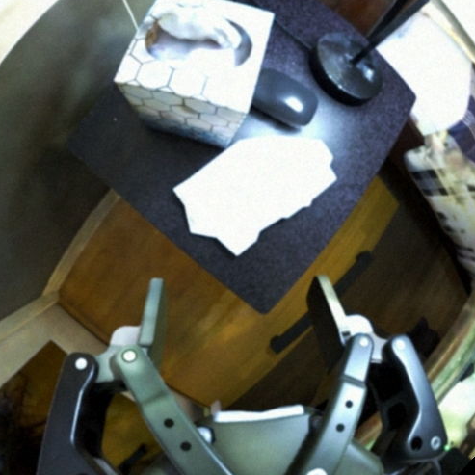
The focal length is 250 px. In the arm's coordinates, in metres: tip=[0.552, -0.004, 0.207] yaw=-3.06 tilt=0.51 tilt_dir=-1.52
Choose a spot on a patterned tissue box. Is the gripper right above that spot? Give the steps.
Patterned tissue box: pixel (187, 67)
Where the gripper would land: (218, 237)
Error right in the image ≈ -0.034 m
Error up in the image ≈ 0.154 m
Image right, in the arm's axes = (cos(yaw), sin(yaw)) = (cos(-3.06), sin(-3.06)) = (-0.997, -0.082)
Image up, in the arm's axes = (-sin(yaw), cos(yaw)) = (0.082, -0.997)
Move = error right × image right + error up × image up = -0.034 × (-0.997, -0.082) + 0.154 × (0.082, -0.997) = (0.047, -0.151) m
Goal = tip + move = (0.552, -0.004) + (0.047, -0.151) = (0.599, -0.155) m
Length of the move = √(0.047² + (-0.151)²) = 0.158 m
Lined up (within 0.02 m)? 0.158 ≥ 0.02, so no
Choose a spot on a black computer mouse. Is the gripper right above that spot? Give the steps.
Black computer mouse: pixel (281, 92)
Where the gripper would land: (218, 237)
Error right in the image ≈ 0.075 m
Error up in the image ≈ 0.178 m
Image right, in the arm's axes = (cos(yaw), sin(yaw)) = (cos(-3.06), sin(-3.06)) = (-0.997, -0.082)
Image up, in the arm's axes = (-sin(yaw), cos(yaw)) = (0.082, -0.997)
Move = error right × image right + error up × image up = 0.075 × (-0.997, -0.082) + 0.178 × (0.082, -0.997) = (-0.060, -0.184) m
Goal = tip + move = (0.552, -0.004) + (-0.060, -0.184) = (0.492, -0.188) m
Length of the move = √((-0.060)² + (-0.184)²) = 0.194 m
Lined up (within 0.02 m)? 0.194 ≥ 0.02, so no
